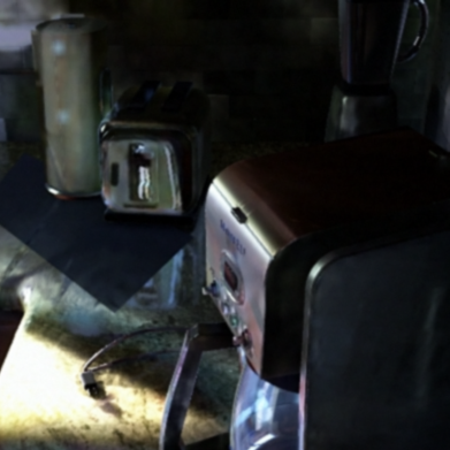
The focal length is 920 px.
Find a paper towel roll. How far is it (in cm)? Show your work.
Position in the image: (63, 144)
Opposite edges: (68, 17), (77, 191)
Apparent size = sqrt((77 - 68)^2 + (191 - 17)^2) = 174 px
Physical size ≈ 29.3 cm
Depth = focal length * physical size / apparent size = 920 * 29.3 / 174 = 154.9 cm
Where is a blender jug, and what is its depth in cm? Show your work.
Position in the image: (379, 28)
Opposite edges: (340, 47), (419, 47)
Apparent size = 419 - 340 = 79 px
Physical size ≈ 13.9 cm
Depth = focal length * physical size / apparent size = 920 * 13.9 / 79 = 161.9 cm
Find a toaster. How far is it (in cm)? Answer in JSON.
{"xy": [168, 187], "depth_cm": 145.7}
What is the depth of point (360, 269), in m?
0.688
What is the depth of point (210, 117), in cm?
157.0
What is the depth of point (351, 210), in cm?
70.6
